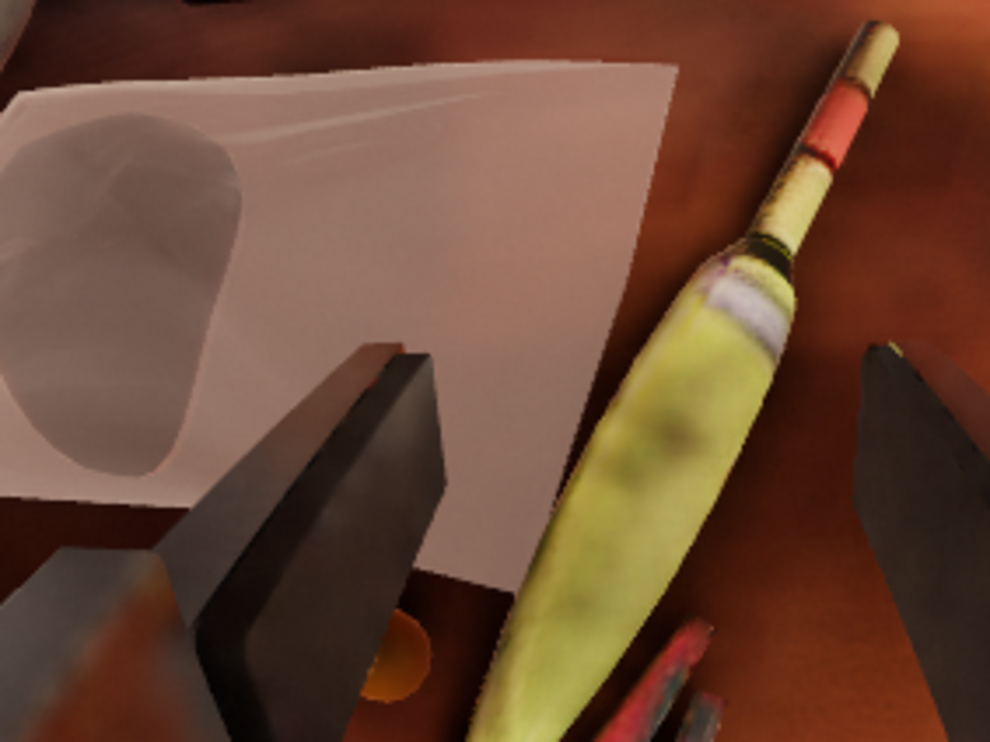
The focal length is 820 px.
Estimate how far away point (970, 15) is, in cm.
12.9
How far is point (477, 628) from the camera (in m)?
0.094
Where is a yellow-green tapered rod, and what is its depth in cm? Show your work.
Location: (711, 341)
Edge pixels: (521, 584), (629, 642)
Span in pixels = √((629 − 521)² + (642 − 584)²) = 123 px
Real span ≈ 1.3 cm
Depth = focal length × real span ÷ span in pixels = 820 × 1.3 ÷ 123 = 8.7 cm
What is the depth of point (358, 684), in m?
0.053
